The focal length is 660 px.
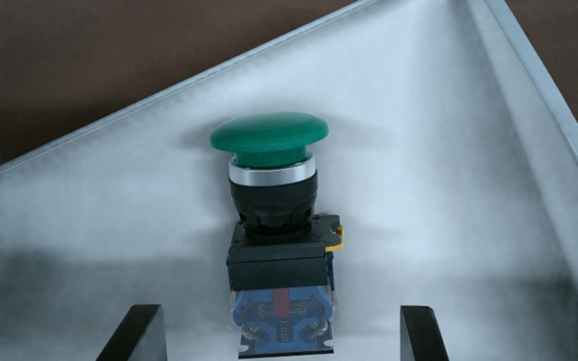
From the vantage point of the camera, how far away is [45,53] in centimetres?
31.8

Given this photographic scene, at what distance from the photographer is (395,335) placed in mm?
249

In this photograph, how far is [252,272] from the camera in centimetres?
21.3

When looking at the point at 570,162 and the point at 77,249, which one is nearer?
the point at 570,162

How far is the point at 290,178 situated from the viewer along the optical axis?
20.5 cm

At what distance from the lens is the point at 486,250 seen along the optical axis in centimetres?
24.1

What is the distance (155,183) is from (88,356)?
7.4 cm

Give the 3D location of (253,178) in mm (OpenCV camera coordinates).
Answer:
(-11, -1, 205)

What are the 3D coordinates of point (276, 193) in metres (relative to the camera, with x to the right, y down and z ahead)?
(-0.004, 0.004, 0.204)

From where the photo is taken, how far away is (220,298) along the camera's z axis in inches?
9.73

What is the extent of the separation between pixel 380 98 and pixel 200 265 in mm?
90

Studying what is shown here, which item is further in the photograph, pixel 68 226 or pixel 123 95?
pixel 123 95

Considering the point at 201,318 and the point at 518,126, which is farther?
the point at 201,318

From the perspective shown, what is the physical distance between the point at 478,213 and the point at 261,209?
0.08 m

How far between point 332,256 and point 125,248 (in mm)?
78

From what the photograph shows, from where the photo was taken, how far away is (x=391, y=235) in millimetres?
241

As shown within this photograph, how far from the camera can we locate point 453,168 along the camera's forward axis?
235 millimetres
